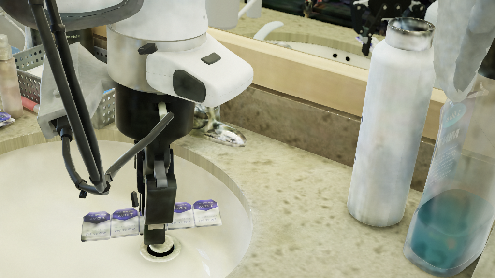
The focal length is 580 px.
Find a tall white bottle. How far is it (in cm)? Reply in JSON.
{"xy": [404, 89], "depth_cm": 61.3}
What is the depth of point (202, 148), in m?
0.850
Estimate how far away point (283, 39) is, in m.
0.825
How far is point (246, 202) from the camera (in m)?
0.745
